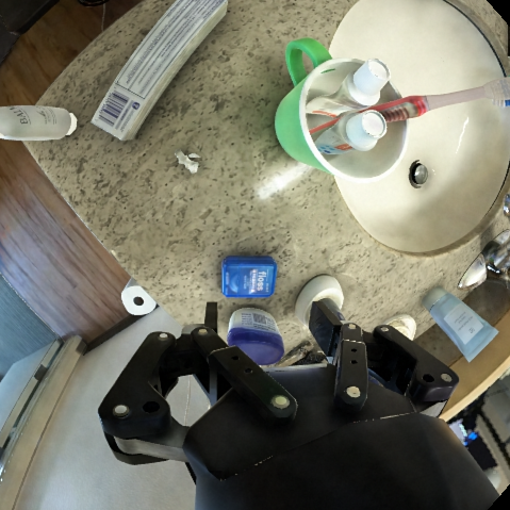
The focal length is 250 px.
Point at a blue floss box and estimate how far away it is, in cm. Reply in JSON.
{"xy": [243, 272], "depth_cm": 23.3}
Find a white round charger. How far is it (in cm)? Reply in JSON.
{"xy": [303, 305], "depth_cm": 24.6}
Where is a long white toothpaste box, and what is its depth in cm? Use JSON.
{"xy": [186, 35], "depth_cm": 13.6}
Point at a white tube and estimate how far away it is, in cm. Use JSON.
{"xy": [17, 116], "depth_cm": 10.7}
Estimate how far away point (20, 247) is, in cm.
115.5
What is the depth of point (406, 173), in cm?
34.1
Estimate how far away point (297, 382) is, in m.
0.083
